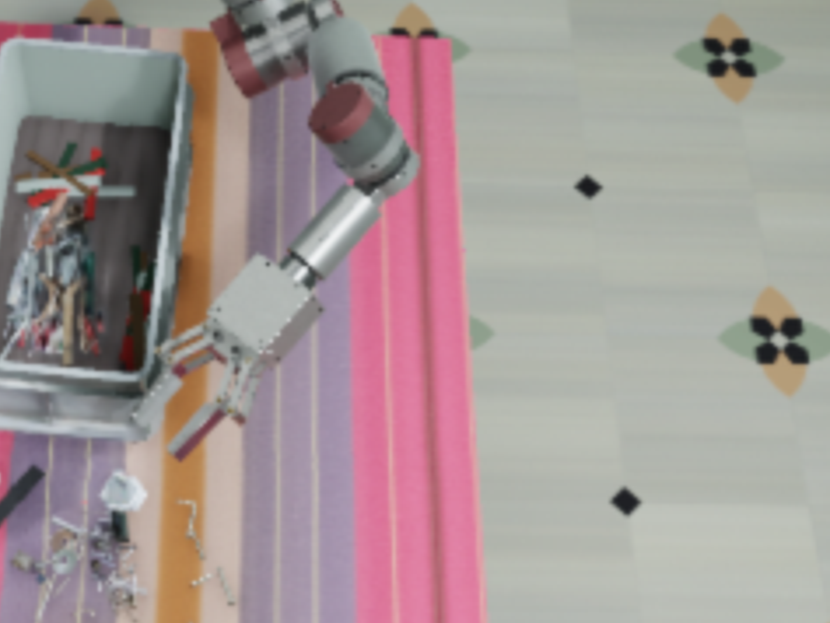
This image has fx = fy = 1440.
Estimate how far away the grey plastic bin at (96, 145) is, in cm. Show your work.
True size ~ 46.8 cm
Edge pixels: (46, 433), (90, 46)
Size in the image = sqrt((90 - 46)**2 + (433 - 46)**2) = 389 px
Depth = focal length * true size / size in the image = 1440 * 46.8 / 389 = 173.2 cm
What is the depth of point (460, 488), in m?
1.664
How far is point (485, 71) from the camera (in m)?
2.732
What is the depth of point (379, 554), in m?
1.626
